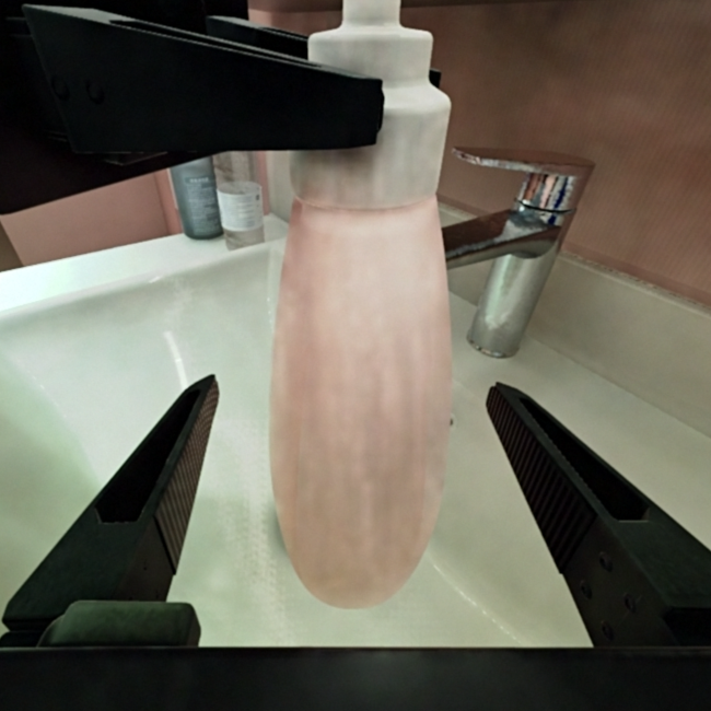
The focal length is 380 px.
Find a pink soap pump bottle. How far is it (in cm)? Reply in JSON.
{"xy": [383, 487], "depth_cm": 8.5}
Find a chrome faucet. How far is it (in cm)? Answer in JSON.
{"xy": [513, 235], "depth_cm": 23.5}
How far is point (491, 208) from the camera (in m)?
0.370
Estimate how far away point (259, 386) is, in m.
0.426
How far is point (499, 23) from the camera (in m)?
0.309
